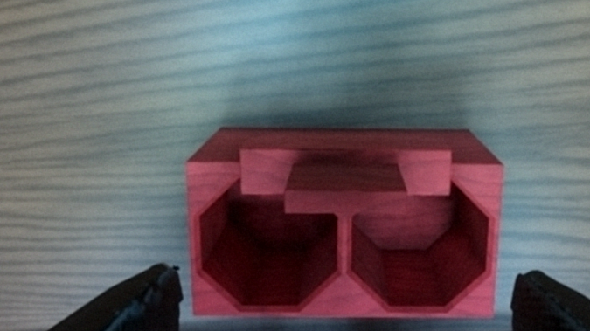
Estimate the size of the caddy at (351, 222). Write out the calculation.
Actual size ≈ 10.2 cm
Endpoints: (188, 221), (499, 224)
Apparent size = √((499 − 188)² + (224 − 221)²) = 311 px
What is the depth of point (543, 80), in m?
0.212
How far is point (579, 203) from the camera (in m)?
0.222
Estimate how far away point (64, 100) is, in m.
0.211
